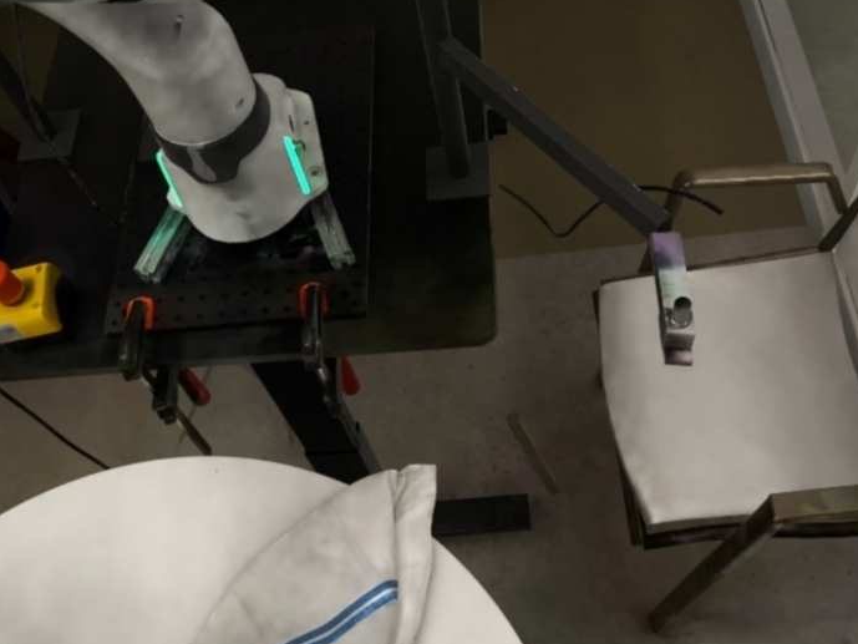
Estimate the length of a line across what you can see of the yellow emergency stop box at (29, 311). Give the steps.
True size: about 9.1 cm
Edge pixels: (20, 269), (37, 348)
Size in pixels = sqrt((37 - 20)^2 + (348 - 269)^2) = 81 px
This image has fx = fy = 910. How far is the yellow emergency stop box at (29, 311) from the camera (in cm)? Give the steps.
Depth = focal length * true size / size in pixels = 910 * 9.1 / 81 = 102.2 cm
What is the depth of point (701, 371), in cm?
141.5
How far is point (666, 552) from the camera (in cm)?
169.4
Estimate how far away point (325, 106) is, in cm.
115.1
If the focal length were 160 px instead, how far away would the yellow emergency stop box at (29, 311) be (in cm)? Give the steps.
Depth = focal length * true size / size in pixels = 160 * 9.1 / 81 = 18.0 cm
